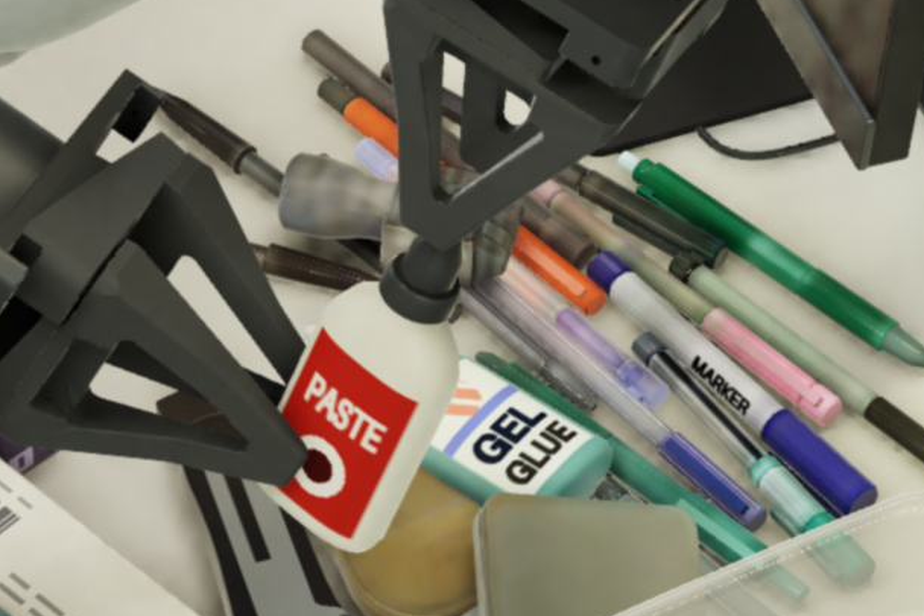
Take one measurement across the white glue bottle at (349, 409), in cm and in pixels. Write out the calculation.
Physical size ~ 4.2 cm
Edges: (290, 380), (426, 448)
Apparent size = sqrt((426 - 290)**2 + (448 - 380)**2) = 152 px
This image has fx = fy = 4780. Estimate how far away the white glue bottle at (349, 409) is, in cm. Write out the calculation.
Depth = focal length * physical size / apparent size = 4780 * 4.2 / 152 = 132.1 cm
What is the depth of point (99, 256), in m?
1.25
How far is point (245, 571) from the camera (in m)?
1.46
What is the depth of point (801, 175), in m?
1.60
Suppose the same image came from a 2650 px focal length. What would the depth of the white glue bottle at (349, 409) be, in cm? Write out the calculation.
Depth = focal length * physical size / apparent size = 2650 * 4.2 / 152 = 73.2 cm
